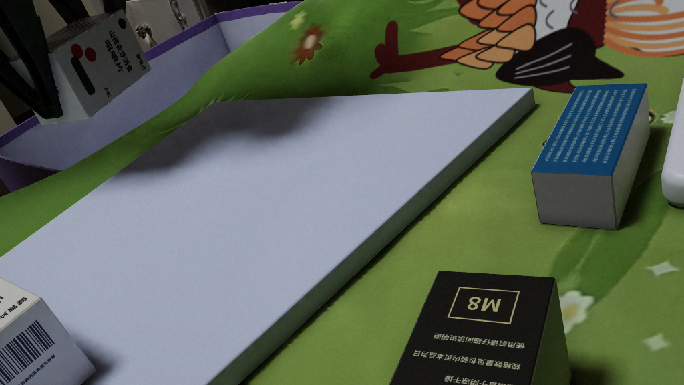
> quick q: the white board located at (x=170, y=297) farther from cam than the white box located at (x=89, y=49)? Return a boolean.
false
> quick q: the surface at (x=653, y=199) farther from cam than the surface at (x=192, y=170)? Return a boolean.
false
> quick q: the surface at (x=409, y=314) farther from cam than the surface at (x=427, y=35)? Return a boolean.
false
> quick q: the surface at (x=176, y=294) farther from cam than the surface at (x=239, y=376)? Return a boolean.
true
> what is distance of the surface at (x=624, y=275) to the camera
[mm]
208 millimetres
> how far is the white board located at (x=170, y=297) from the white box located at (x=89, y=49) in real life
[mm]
176 millimetres
